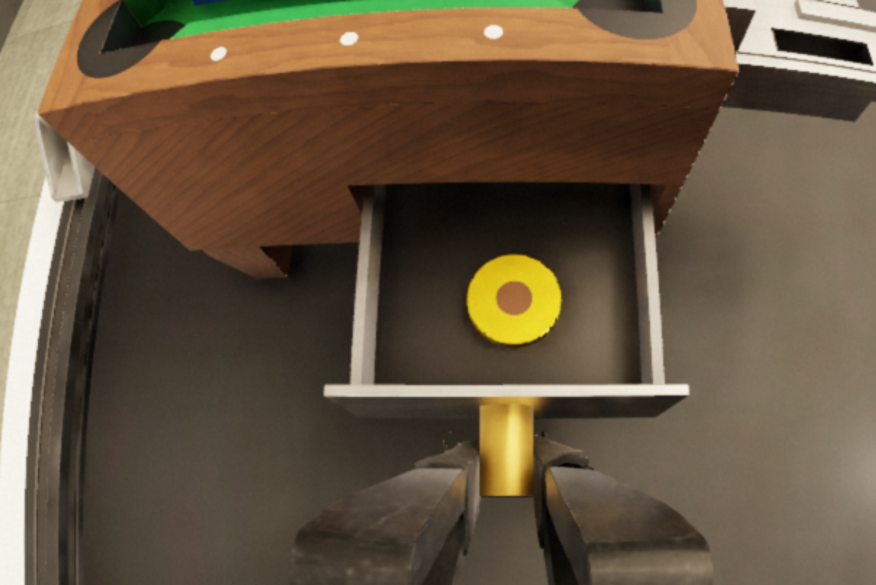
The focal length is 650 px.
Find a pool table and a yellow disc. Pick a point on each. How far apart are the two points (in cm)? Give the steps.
Pool table: pixel (169, 114), depth ≈ 11.9 cm
Yellow disc: pixel (531, 292), depth ≈ 17.9 cm
Gap across the image ≈ 8.6 cm
Depth gap = 17.9 - 11.9 = 6.0 cm
Straight-line distance = √(gap across the image² + depth gap²) = √(8.6² + 6.0²) = 10.5 cm
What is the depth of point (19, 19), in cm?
117.9
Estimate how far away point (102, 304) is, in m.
0.237
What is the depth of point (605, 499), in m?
0.117
